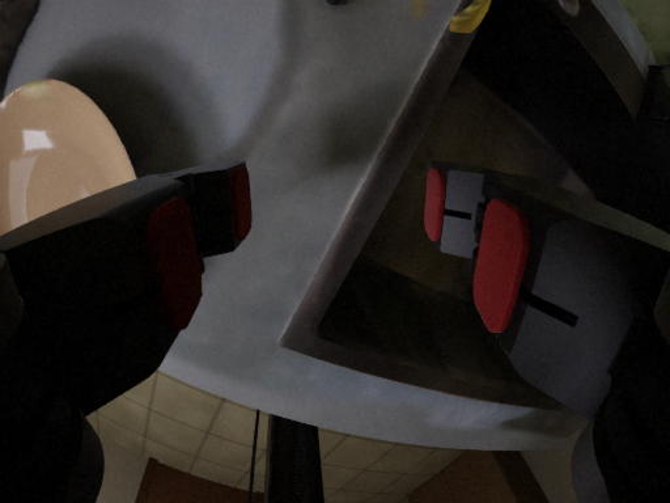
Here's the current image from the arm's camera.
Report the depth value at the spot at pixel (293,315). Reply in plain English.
About 253 mm.
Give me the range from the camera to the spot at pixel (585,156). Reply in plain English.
Somewhere near 370 mm.
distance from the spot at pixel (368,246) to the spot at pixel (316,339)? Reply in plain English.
229 mm or so.
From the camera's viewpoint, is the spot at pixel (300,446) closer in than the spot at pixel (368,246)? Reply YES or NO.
NO
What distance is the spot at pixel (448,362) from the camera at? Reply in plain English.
The camera is 327 mm from the spot at pixel (448,362).
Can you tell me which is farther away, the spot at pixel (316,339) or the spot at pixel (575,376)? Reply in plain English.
The spot at pixel (316,339) is farther.
